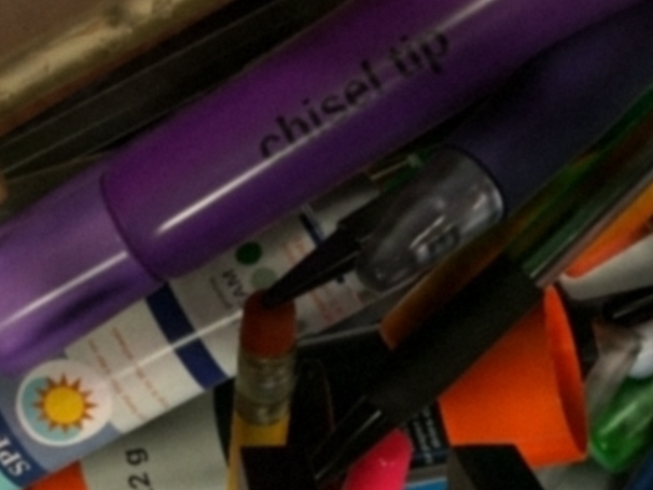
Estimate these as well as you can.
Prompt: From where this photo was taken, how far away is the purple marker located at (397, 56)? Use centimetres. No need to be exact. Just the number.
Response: 20

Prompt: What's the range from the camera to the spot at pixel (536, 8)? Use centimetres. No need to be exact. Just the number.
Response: 20

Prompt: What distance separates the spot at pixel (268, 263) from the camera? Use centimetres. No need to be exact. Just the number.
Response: 24

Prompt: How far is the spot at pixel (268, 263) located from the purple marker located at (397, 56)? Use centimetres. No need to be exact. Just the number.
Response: 5

